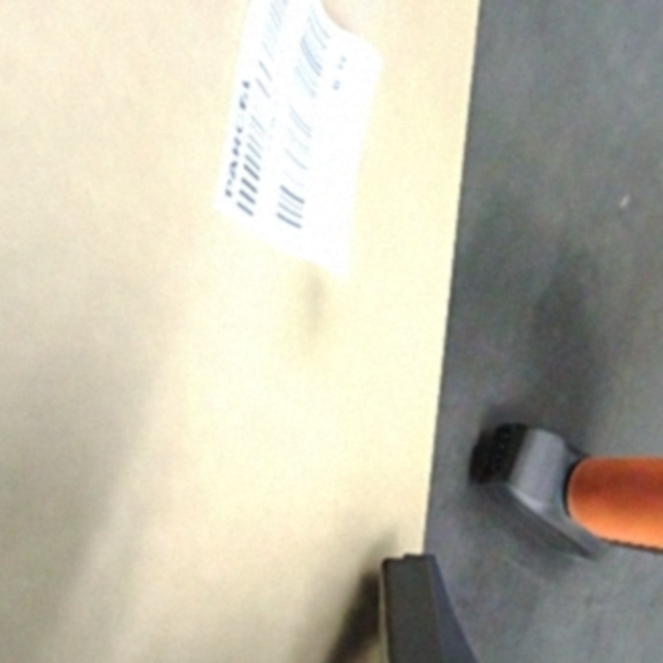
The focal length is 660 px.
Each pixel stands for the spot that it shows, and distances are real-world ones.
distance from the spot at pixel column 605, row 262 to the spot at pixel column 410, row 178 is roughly 9 inches
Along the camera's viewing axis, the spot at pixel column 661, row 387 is 14 inches out.
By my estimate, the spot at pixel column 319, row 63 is 5 inches from the camera.
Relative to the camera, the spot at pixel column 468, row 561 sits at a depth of 10 inches.
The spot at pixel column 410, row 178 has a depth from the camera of 6 inches.
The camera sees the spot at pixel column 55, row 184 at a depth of 3 inches.
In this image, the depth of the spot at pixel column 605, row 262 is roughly 13 inches.
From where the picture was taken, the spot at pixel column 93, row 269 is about 3 inches away.
